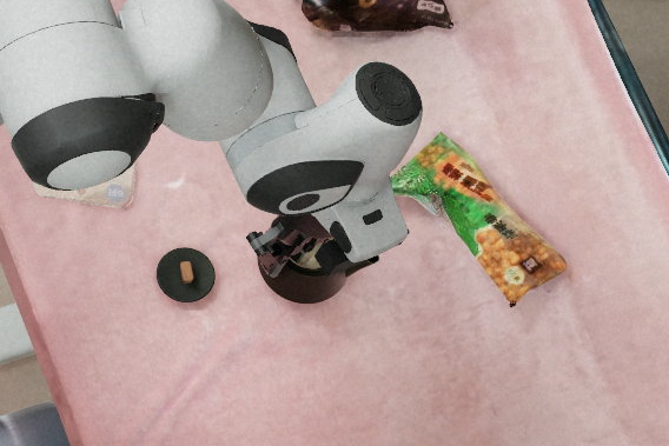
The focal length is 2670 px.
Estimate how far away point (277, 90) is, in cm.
242.6
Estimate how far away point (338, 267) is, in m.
2.540
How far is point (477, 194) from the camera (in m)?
2.778
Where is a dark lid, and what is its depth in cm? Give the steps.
Position in the image: (185, 270)
Edges: (156, 274), (215, 274)
Size in pixels = 215 - 156 = 59 px
Actual size ~ 6.0 cm
Depth = focal length * actual size / size in pixels = 2670 * 6.0 / 59 = 271.5 cm
